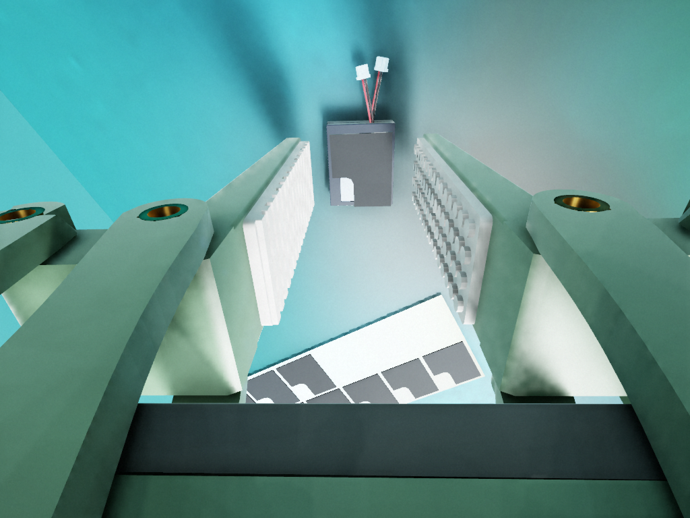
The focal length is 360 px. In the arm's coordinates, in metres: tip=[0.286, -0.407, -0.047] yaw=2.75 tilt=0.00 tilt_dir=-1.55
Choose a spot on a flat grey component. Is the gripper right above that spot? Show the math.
Flat grey component: pixel (342, 185)
Spot straight below the gripper: (361, 162)
Gap right in the image ≈ -0.007 m
Gap up in the image ≈ -0.009 m
Image right, in the arm's axes = (cos(yaw), sin(yaw)) = (cos(2.75), sin(2.75)) = (-0.924, 0.382)
Image up, in the arm's axes = (-sin(yaw), cos(yaw)) = (-0.382, -0.924)
Move = gap right × image right + gap up × image up = -0.007 × (-0.924, 0.382) + (-0.009) × (-0.382, -0.924) = (0.010, 0.006) m
Target = tip + move = (0.286, -0.407) + (0.010, 0.006) = (0.296, -0.401) m
Distance to move = √(0.010² + 0.006²) = 0.012 m
Lined up (within 0.02 m)? 0.012 < 0.02, so yes
